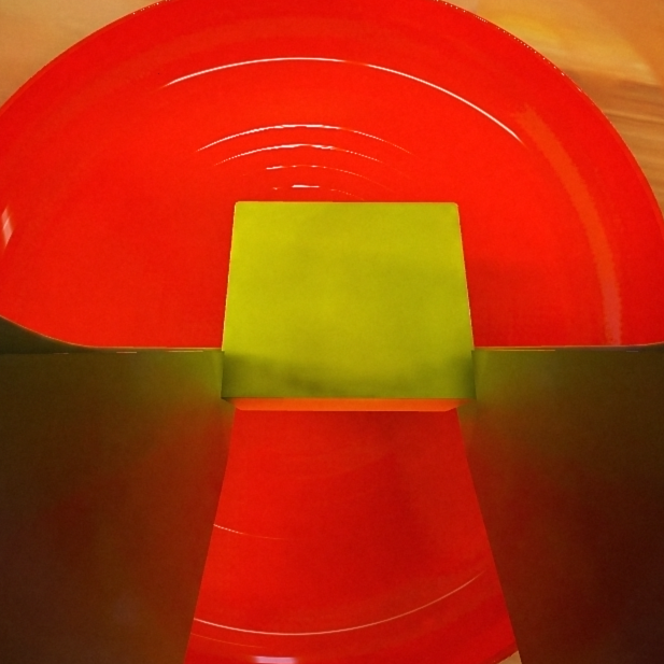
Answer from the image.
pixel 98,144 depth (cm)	19.4
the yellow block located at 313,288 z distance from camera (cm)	11.4
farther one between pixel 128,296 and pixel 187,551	pixel 128,296
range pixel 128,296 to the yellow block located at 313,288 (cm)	8.2
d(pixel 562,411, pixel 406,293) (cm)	4.7
